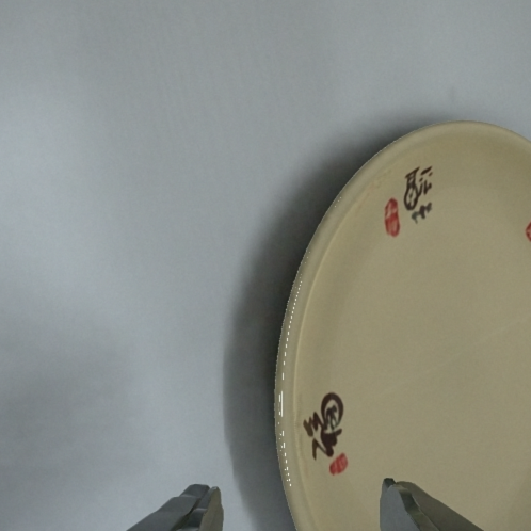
By how much, and which way, is point (95, 20) off to the side of the gripper?
Answer: 4.8 centimeters left to line up with point (95, 20).
Horizontally speaking, is point (83, 501) right of the tool tip? Reply YES or NO.
Answer: NO
Is point (90, 12) to your left, gripper-wise? Reply YES or NO.
Answer: YES
As the gripper's camera sees it, which way, up or down, to aim at point (95, 20)?
Answer: Looks like up.
